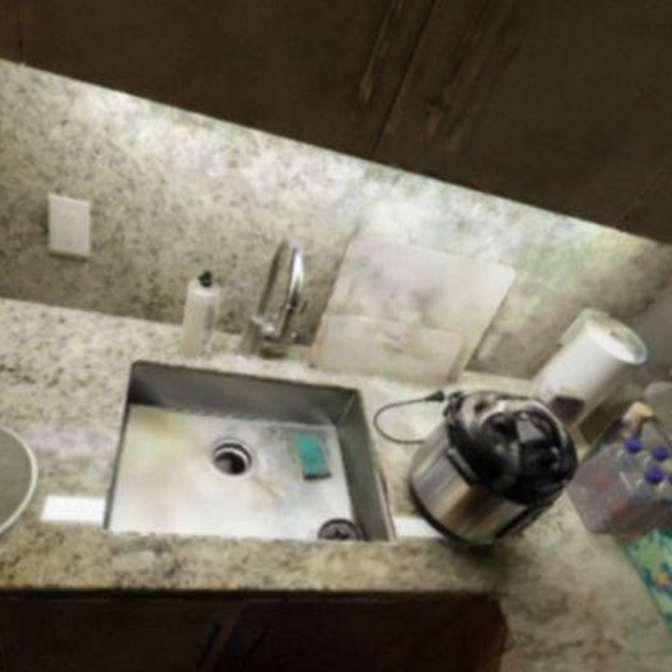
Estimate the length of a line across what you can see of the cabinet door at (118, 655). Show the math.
Actual size: about 39.9 cm
Edges: (4, 655), (217, 655)
Apparent size = 217 - 4 = 213 px
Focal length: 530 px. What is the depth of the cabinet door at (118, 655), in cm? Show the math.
Depth = focal length * actual size / apparent size = 530 * 39.9 / 213 = 99.3 cm
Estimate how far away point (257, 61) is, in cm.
59.0
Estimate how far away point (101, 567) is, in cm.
79.5
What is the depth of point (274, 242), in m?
1.10
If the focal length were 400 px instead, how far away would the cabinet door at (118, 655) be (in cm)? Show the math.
Depth = focal length * actual size / apparent size = 400 * 39.9 / 213 = 74.9 cm
